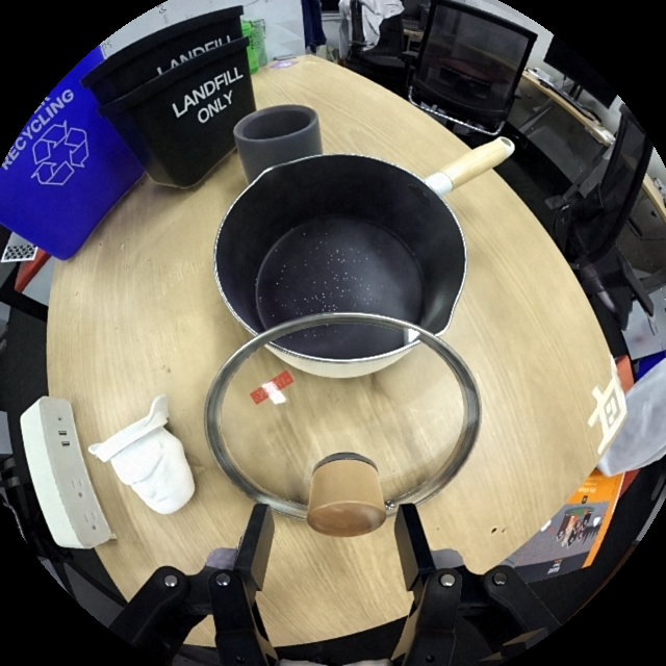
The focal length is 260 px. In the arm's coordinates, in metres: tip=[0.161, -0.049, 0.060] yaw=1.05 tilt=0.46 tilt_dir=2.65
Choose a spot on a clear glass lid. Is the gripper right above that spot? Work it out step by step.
Clear glass lid: at (326, 383)
Going straight down, the gripper lands at: (334, 495)
Gap right in the picture ≈ -0.004 m
Gap up in the picture ≈ 0.063 m
Picture right, in the arm's axes = (cos(yaw), sin(yaw)) = (cos(1.05), sin(1.05)) = (0.498, 0.867)
Picture up, in the arm's axes = (-sin(yaw), cos(yaw)) = (-0.867, 0.498)
Move = gap right × picture right + gap up × picture up = -0.004 × (0.498, 0.867) + 0.063 × (-0.867, 0.498) = (-0.057, 0.028) m
New position = tip + move = (0.161, -0.049) + (-0.057, 0.028) = (0.104, -0.021) m
Distance to move = √((-0.057)² + 0.028²) = 0.064 m
Lined up (within 0.02 m)? 0.064 ≥ 0.02, so no
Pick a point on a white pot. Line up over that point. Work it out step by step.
White pot: at (360, 256)
Going straight down, the gripper lands at: (334, 495)
Gap right in the picture ≈ 0.023 m
Gap up in the picture ≈ 0.183 m
Picture right, in the arm's axes = (cos(yaw), sin(yaw)) = (cos(1.05), sin(1.05)) = (0.498, 0.867)
Picture up, in the arm's axes = (-sin(yaw), cos(yaw)) = (-0.867, 0.498)
Move = gap right × picture right + gap up × picture up = 0.023 × (0.498, 0.867) + 0.183 × (-0.867, 0.498) = (-0.147, 0.111) m
New position = tip + move = (0.161, -0.049) + (-0.147, 0.111) = (0.014, 0.062) m
Distance to move = √((-0.147)² + 0.111²) = 0.184 m
Already lined up (within 0.02 m)? 0.184 ≥ 0.02, so no
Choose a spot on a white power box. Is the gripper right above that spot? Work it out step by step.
White power box: at (58, 428)
Going straight down, the gripper lands at: (334, 495)
Gap right in the picture ≈ -0.307 m
Gap up in the picture ≈ -0.009 m (measured in the arm's xy plane; from this camera angle, the point appears above the landing spot)
Picture right, in the arm's axes = (cos(yaw), sin(yaw)) = (cos(1.05), sin(1.05)) = (0.498, 0.867)
Picture up, in the arm's axes = (-sin(yaw), cos(yaw)) = (-0.867, 0.498)
Move = gap right × picture right + gap up × picture up = -0.307 × (0.498, 0.867) + (-0.009) × (-0.867, 0.498) = (-0.145, -0.271) m
New position = tip + move = (0.161, -0.049) + (-0.145, -0.271) = (0.016, -0.320) m
Distance to move = √((-0.145)² + (-0.271)²) = 0.307 m
Lined up (within 0.02 m)? 0.307 ≥ 0.02, so no
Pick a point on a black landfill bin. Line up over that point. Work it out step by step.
Black landfill bin: at (161, 132)
Going straight down, the gripper lands at: (334, 495)
Gap right in the picture ≈ -0.179 m
Gap up in the picture ≈ 0.298 m
Picture right, in the arm's axes = (cos(yaw), sin(yaw)) = (cos(1.05), sin(1.05)) = (0.498, 0.867)
Picture up, in the arm's axes = (-sin(yaw), cos(yaw)) = (-0.867, 0.498)
Move = gap right × picture right + gap up × picture up = -0.179 × (0.498, 0.867) + 0.298 × (-0.867, 0.498) = (-0.348, -0.007) m
New position = tip + move = (0.161, -0.049) + (-0.348, -0.007) = (-0.187, -0.056) m
Distance to move = √((-0.348)² + (-0.007)²) = 0.348 m
Already lined up (within 0.02 m)? 0.348 ≥ 0.02, so no
